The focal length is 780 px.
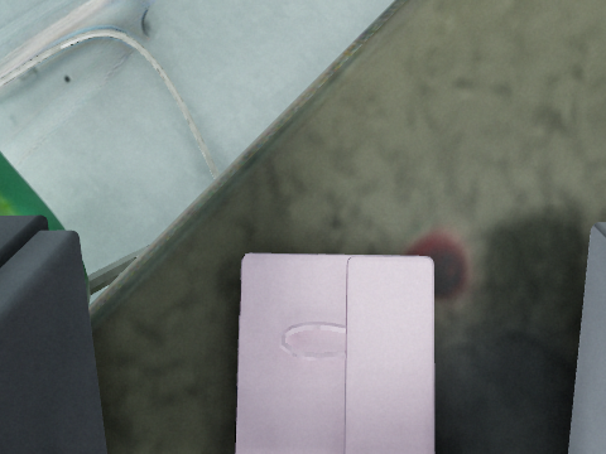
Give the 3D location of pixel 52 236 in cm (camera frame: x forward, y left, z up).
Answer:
(6.2, 2.0, -0.1)

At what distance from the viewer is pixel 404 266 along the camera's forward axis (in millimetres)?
79

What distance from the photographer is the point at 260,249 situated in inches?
3.38

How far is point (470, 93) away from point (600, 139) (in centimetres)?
1.5

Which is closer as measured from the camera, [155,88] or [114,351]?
[114,351]

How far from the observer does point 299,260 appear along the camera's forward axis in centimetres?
8.1

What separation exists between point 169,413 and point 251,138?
0.937 ft

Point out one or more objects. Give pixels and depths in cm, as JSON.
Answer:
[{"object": "thin cord", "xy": [128, 40], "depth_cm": 36.8}]

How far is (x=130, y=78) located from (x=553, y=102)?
308mm

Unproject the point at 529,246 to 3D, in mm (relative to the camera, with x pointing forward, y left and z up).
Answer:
(85, -24, -2)

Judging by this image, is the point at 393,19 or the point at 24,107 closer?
the point at 393,19

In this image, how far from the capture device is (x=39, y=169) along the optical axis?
1.192ft

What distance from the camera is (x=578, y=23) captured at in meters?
0.089

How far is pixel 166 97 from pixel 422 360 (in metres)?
0.308

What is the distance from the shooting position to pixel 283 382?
7.9 centimetres

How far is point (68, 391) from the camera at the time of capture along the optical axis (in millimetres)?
61

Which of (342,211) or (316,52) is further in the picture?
(316,52)

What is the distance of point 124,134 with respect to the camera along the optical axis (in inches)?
14.36
